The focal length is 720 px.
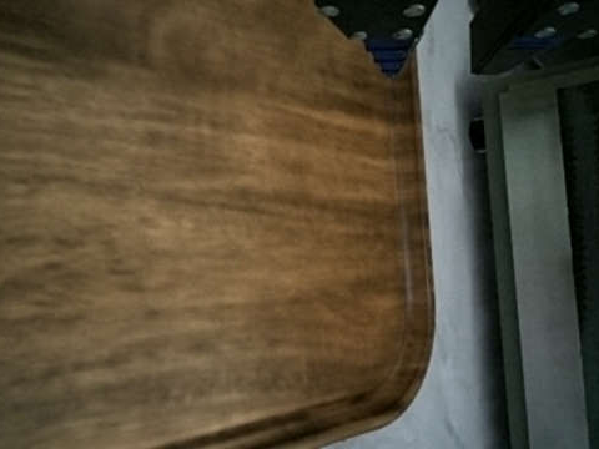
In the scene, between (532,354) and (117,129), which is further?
(532,354)

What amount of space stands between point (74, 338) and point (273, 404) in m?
0.101

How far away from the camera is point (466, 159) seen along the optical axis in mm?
467

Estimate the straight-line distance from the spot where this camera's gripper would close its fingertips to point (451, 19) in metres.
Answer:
0.313

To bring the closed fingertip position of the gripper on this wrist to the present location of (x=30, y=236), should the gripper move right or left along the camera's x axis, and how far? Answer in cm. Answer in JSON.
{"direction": "left", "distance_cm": 11.8}

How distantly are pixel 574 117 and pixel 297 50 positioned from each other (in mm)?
181

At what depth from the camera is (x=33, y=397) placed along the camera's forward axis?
218 mm

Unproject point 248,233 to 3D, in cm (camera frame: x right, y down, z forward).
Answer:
(-2.1, 0.4, 29.8)

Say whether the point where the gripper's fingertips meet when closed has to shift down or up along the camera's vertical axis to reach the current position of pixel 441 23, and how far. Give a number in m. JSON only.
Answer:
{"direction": "up", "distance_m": 0.085}

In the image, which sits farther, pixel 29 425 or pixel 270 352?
pixel 270 352

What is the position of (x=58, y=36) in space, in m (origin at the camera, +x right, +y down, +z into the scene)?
(-0.081, -0.063, 0.237)

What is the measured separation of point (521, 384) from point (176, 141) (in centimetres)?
27.4

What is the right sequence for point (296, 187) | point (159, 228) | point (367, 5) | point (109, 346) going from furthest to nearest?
point (296, 187) → point (159, 228) → point (109, 346) → point (367, 5)

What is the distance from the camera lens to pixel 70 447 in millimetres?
226

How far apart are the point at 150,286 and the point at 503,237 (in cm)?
26.0

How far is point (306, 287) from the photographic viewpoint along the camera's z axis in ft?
1.061

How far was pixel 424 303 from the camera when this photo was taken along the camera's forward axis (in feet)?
1.260

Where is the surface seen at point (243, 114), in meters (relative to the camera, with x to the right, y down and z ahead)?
(-0.024, -0.047, 0.303)

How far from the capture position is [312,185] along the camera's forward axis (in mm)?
334

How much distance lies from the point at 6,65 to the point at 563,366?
33.8cm

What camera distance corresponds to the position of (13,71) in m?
0.224

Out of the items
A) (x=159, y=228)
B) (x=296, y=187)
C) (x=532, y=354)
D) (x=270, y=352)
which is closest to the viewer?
(x=159, y=228)

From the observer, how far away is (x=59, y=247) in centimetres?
23.0

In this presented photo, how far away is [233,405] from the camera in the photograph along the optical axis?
28.2 centimetres

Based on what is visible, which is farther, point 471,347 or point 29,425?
point 471,347

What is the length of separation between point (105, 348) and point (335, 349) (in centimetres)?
12.7

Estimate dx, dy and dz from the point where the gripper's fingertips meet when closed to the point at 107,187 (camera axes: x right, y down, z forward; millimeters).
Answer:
(-100, 31, 68)
